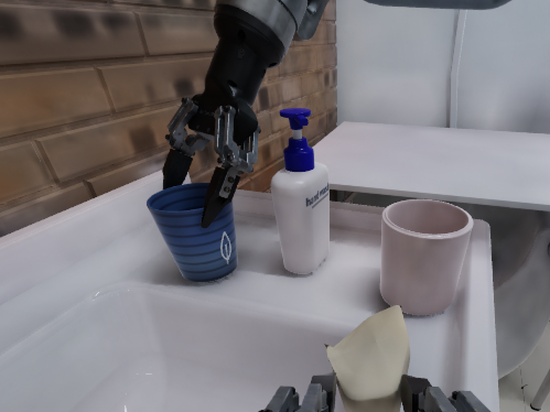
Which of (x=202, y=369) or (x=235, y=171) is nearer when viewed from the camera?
(x=235, y=171)

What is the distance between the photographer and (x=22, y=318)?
0.384 meters

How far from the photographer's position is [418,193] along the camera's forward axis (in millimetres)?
650

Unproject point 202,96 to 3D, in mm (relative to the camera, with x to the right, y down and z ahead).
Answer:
(-60, -101, 405)

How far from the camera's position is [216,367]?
15.46 inches

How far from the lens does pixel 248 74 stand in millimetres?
376

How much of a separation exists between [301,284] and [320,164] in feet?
0.433

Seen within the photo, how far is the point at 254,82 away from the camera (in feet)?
1.251

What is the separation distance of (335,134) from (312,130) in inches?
3.54

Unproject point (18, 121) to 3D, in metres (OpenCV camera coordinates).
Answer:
(-0.256, -0.074, 0.465)

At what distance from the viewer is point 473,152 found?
0.852 metres

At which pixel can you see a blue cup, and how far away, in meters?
[197, 253], 0.377 meters

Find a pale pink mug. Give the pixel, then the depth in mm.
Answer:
(435, 256), 265 mm

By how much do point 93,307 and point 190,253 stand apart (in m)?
0.126

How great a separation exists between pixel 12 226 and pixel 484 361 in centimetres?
50.4

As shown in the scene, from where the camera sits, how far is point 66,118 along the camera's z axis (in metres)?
0.509

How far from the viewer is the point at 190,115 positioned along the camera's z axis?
40.6 cm

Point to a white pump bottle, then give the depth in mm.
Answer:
(295, 190), 343 mm
